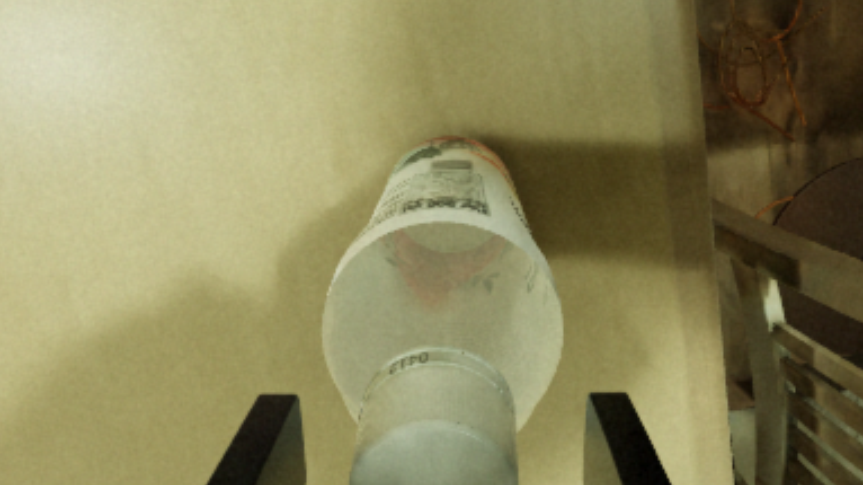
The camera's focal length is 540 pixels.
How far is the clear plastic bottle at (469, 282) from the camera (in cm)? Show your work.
Actual size: about 5.7 cm
Edges: (334, 275), (556, 288)
Size in the image = sqrt((556 - 334)^2 + (288 - 275)^2) = 222 px
Distance = focal length * actual size / size in the image = 540 * 5.7 / 222 = 13.9 cm
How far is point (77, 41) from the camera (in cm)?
27.3
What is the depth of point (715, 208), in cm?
63.6
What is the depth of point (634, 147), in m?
0.29
